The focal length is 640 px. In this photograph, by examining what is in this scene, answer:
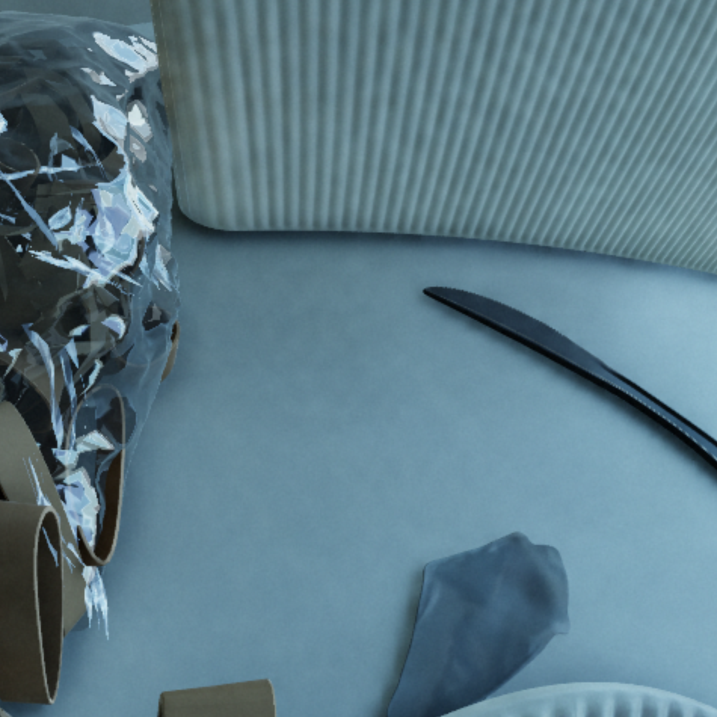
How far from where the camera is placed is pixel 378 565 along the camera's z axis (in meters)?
0.165

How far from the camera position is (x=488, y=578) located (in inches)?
6.57

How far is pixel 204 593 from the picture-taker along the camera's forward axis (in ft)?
0.487

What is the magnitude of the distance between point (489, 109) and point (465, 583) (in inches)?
6.34

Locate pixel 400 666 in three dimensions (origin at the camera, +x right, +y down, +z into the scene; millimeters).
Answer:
(13, 76, 147)

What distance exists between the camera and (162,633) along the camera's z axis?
139 mm

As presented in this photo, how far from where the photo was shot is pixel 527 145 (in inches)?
9.24

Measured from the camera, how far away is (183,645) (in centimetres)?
13.8

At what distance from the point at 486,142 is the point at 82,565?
0.199 meters

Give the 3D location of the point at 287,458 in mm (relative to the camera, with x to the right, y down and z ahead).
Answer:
(-20, 29, 182)

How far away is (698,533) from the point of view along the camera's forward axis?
19.8cm

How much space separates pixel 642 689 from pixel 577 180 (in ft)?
0.632

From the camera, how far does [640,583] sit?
17.9cm

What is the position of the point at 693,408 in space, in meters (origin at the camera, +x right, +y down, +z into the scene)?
(0.139, 0.013, 0.240)

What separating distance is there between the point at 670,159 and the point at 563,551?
17.5cm

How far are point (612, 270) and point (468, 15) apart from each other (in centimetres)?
14.6

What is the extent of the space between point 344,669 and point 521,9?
205 mm

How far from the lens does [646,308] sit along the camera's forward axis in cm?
27.6
